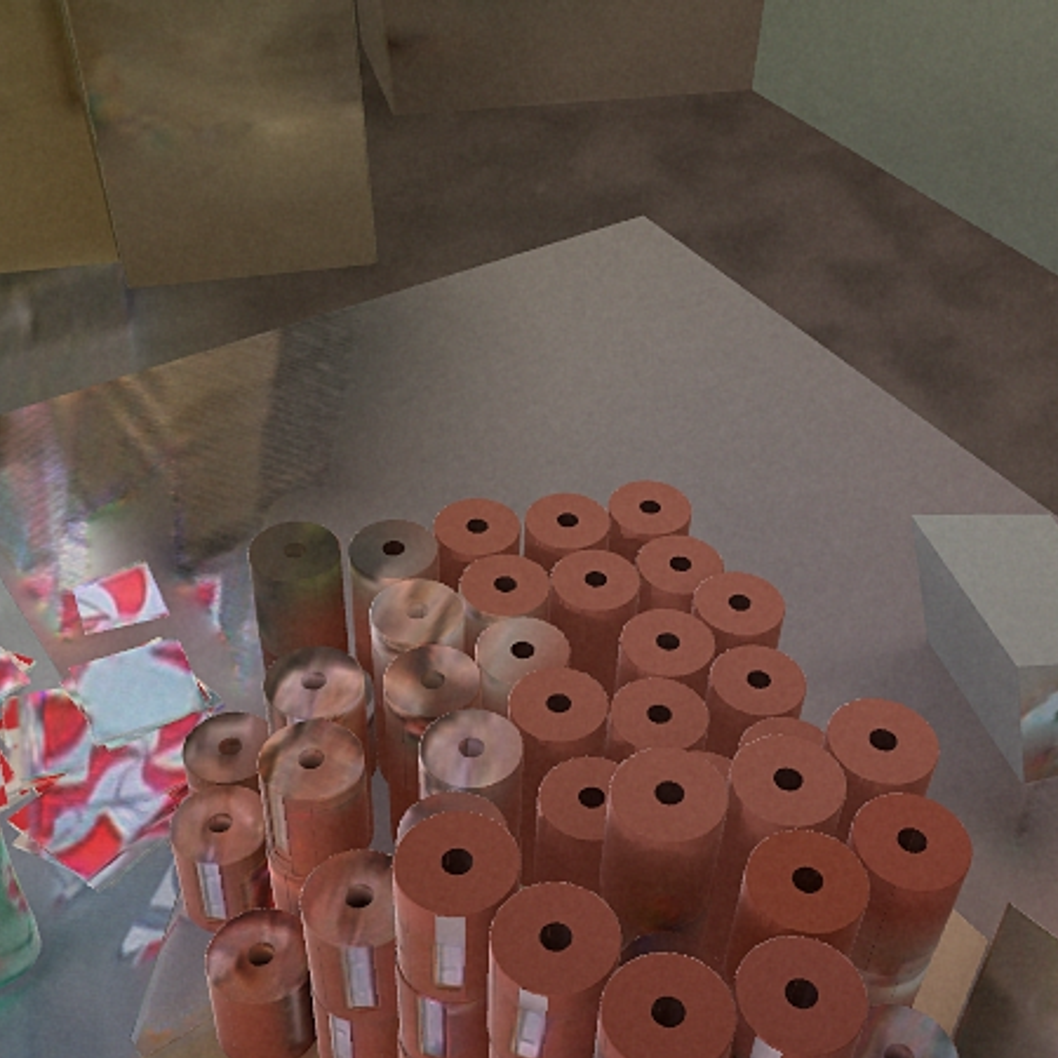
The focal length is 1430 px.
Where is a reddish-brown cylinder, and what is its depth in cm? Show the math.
Position in the image: (657, 1035)
Opposite edges: (597, 1035), (730, 1050)
Span in the image = sqrt((730 - 597)^2 + (1050 - 1035)^2) = 134 px
Physical span: about 7.6 cm
Distance = focal length * physical span / span in the image = 1430 * 7.6 / 134 = 81.1 cm
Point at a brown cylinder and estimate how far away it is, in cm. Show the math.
Position in the image: (530, 934)
Opposite edges: (489, 980), (608, 980)
Span in the image = 608 - 489 = 119 px
Physical span: about 7.2 cm
Distance = focal length * physical span / span in the image = 1430 * 7.2 / 119 = 86.5 cm
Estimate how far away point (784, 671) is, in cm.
116.1
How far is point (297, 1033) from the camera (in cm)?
106.9
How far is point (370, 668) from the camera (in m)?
1.312
